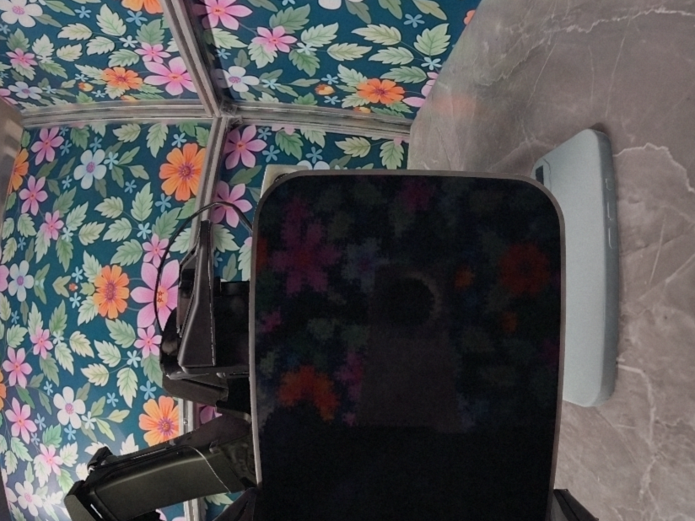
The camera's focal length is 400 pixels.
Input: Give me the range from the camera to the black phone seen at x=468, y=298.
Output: 8.4 centimetres
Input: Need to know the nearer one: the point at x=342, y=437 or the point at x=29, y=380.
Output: the point at x=342, y=437
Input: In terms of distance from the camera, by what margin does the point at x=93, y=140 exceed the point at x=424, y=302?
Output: 68.5 centimetres
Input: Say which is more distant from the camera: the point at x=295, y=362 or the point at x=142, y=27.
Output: the point at x=142, y=27
